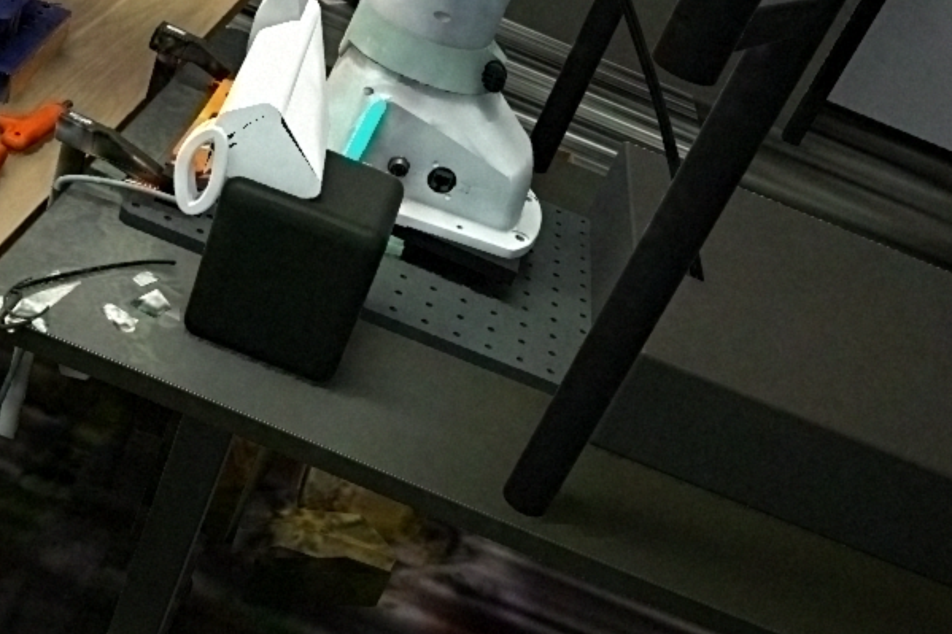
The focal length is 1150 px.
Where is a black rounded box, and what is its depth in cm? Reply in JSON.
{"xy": [323, 264], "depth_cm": 72.3}
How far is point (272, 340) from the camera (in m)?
0.757
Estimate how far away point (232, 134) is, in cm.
70.6
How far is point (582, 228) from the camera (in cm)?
109.9
